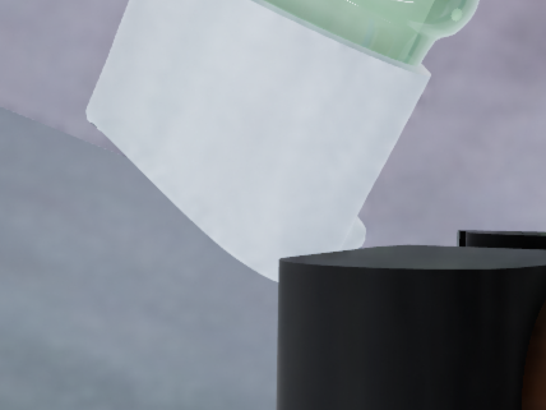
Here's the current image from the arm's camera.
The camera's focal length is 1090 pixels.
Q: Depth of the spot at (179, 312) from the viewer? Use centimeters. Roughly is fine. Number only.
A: 26
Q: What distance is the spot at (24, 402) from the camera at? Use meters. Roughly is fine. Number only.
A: 0.19
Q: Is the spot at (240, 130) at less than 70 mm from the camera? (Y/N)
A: N.
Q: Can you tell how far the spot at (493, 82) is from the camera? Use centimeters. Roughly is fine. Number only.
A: 39
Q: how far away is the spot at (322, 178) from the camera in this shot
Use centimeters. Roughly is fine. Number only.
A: 14
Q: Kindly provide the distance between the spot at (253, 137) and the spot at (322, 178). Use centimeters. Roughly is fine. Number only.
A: 1
